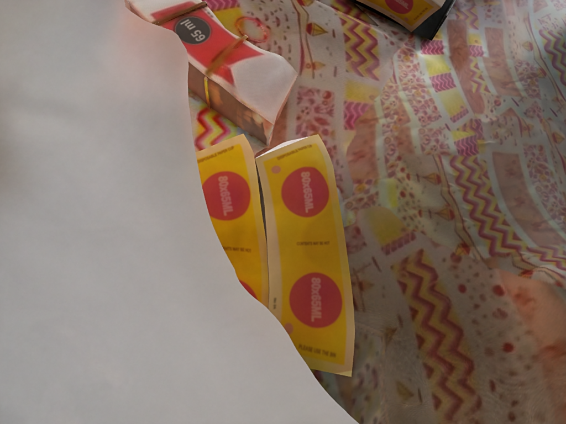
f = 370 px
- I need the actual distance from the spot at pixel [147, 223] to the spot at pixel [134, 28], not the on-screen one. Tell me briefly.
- roughly 85 millimeters
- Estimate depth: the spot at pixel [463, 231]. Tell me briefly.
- It's roughly 383 millimeters from the lens.
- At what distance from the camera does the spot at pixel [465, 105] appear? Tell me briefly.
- The depth is 428 millimeters.
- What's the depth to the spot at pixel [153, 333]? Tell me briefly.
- 147 millimeters or so.
